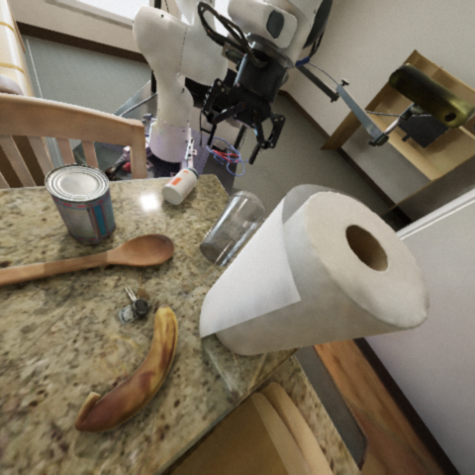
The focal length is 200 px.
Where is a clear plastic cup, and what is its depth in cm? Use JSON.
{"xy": [248, 213], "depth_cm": 42.5}
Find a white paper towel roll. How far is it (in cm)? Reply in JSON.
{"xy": [308, 296], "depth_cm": 16.5}
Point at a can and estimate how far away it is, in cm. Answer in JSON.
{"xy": [94, 220], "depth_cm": 31.7}
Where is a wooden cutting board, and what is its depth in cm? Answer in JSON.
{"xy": [308, 445], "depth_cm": 40.4}
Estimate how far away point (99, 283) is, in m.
0.330
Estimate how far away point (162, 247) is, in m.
0.387
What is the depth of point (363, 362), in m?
1.574
